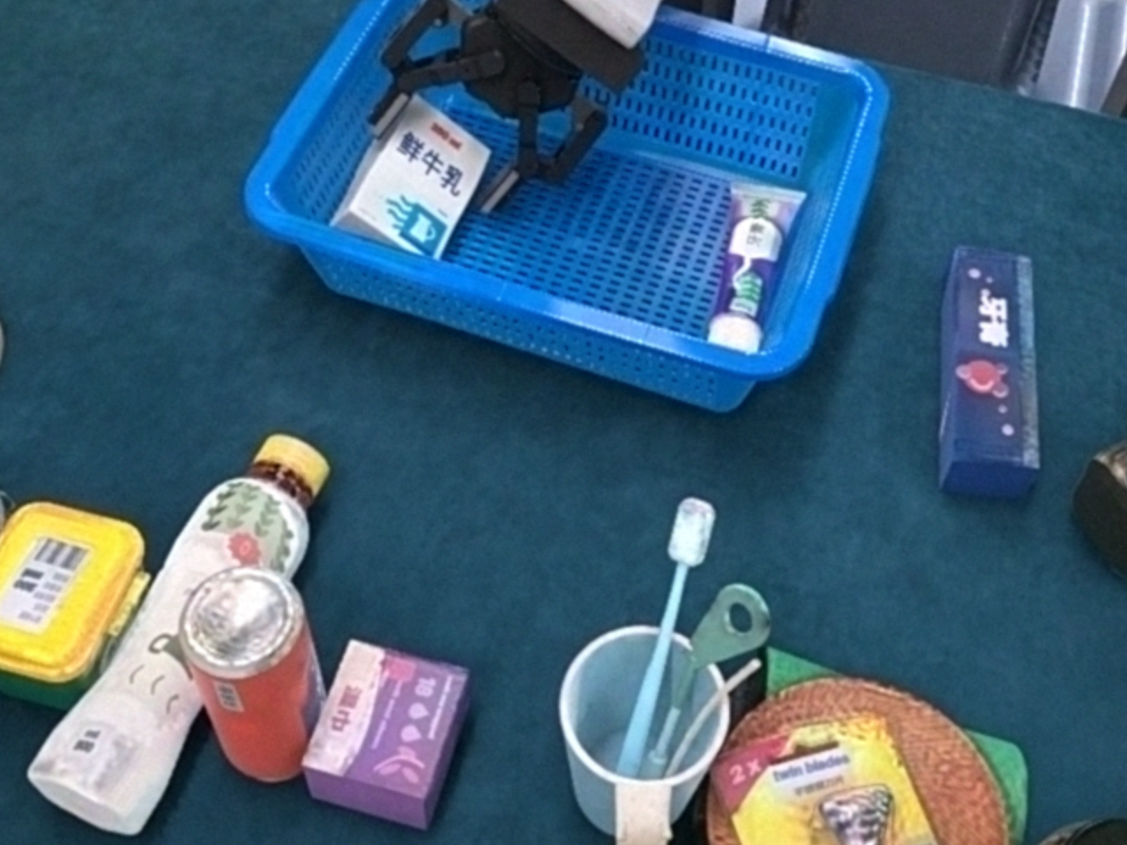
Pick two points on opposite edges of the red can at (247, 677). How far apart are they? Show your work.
Real span ≈ 5.6 cm
Endpoints: (198, 690), (316, 659)
Span in the image = sqrt((316 - 198)^2 + (690 - 659)^2) = 122 px
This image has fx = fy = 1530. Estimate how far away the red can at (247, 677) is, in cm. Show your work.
Depth = focal length * real span / span in the image = 1530 * 5.6 / 122 = 70.2 cm
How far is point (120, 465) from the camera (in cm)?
90.4
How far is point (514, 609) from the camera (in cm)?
86.3
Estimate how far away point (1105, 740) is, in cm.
83.6
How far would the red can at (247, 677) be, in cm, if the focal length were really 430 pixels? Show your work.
Depth = focal length * real span / span in the image = 430 * 5.6 / 122 = 19.7 cm
